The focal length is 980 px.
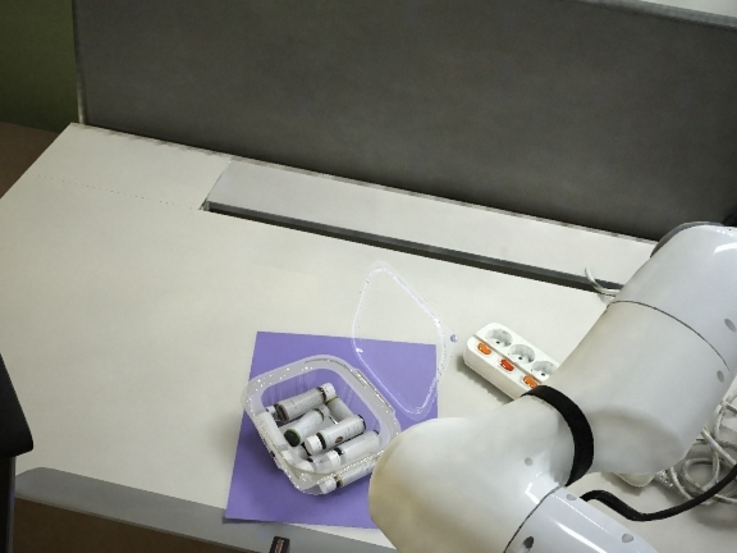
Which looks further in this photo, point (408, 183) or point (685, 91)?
point (408, 183)

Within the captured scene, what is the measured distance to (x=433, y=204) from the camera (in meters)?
1.710

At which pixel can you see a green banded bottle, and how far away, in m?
(323,411), 1.286 m

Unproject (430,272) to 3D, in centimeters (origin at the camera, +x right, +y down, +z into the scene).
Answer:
(9.9, -0.7, 157.0)

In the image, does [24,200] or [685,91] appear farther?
[24,200]

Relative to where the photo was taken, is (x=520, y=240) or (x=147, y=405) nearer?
(x=147, y=405)

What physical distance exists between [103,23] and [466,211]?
69.6 cm

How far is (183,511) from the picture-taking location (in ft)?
3.897

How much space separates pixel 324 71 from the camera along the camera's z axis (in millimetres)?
1636

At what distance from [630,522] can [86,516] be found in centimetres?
121.6

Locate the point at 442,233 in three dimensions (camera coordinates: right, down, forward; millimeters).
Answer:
(124, -72, 1647)

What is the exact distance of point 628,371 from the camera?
0.695 metres

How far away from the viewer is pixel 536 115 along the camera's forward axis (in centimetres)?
159.7

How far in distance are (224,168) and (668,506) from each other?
3.099 feet

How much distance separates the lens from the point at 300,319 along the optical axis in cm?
145.8

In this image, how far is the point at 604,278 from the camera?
159.2cm

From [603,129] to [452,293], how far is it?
36.9 centimetres

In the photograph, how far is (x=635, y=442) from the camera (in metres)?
0.689
